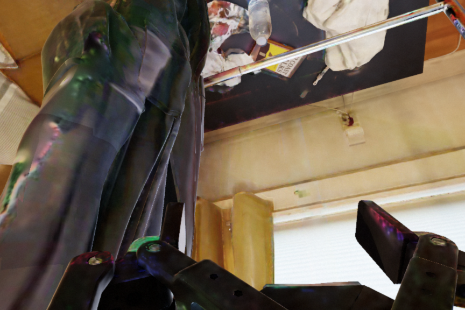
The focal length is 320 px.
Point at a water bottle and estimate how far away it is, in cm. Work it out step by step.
Location: (263, 27)
Opposite edges: (248, 20), (270, 19)
Span in the image = √((270 − 248)² + (20 − 19)²) = 22 px
Real span ≈ 6.3 cm
Distance = focal length × real span ÷ span in the image = 320 × 6.3 ÷ 22 = 91.6 cm
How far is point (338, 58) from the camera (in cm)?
109.2
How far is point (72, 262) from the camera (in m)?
0.10
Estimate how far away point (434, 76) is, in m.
1.60
